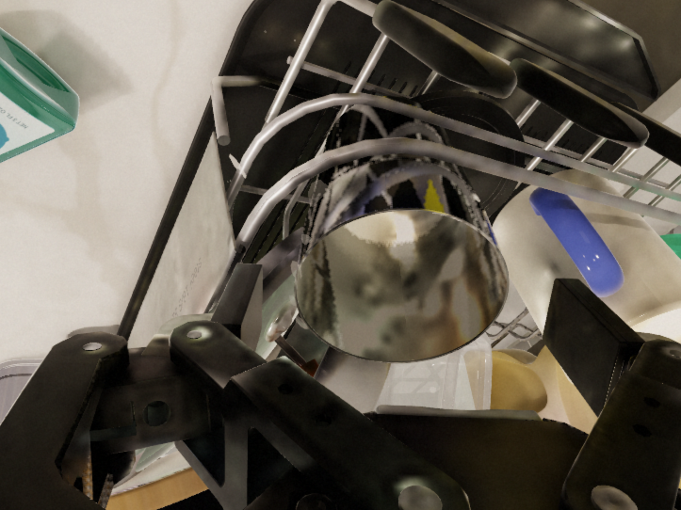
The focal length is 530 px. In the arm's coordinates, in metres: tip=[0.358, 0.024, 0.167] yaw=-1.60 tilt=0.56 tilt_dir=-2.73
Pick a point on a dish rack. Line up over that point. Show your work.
Dish rack: at (170, 293)
Where the gripper would land: (336, 127)
Offset right in the image ~ -0.078 m
Offset up in the image ~ -0.062 m
Image right, in the arm's axes = (cos(yaw), sin(yaw)) = (cos(-1.60), sin(-1.60)) = (-0.029, -1.000)
Image up, in the arm's axes = (-sin(yaw), cos(yaw)) = (1.000, -0.029)
Move = offset right * image right + offset up * image up = -0.078 * (-0.029, -1.000) + (-0.062) * (1.000, -0.029) = (-0.060, 0.080) m
Goal = tip + move = (0.358, 0.024) + (-0.060, 0.080) = (0.298, 0.104) m
Length of the move = sqrt((-0.060)**2 + 0.080**2) = 0.100 m
Lined up to begin with (within 0.02 m)? 0.100 >= 0.02, so no
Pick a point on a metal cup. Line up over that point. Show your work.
Metal cup: at (432, 240)
Where the gripper would land: (336, 127)
Offset right in the image ~ 0.034 m
Offset up in the image ~ -0.030 m
Image right, in the arm's axes = (cos(yaw), sin(yaw)) = (cos(-1.60), sin(-1.60)) = (-0.029, -1.000)
Image up, in the arm's axes = (-sin(yaw), cos(yaw)) = (1.000, -0.029)
Move = offset right * image right + offset up * image up = 0.034 * (-0.029, -1.000) + (-0.030) * (1.000, -0.029) = (-0.031, -0.033) m
Goal = tip + move = (0.358, 0.024) + (-0.031, -0.033) = (0.327, -0.009) m
Length of the move = sqrt((-0.031)**2 + (-0.033)**2) = 0.045 m
Lined up to begin with (within 0.02 m)? 0.045 >= 0.02, so no
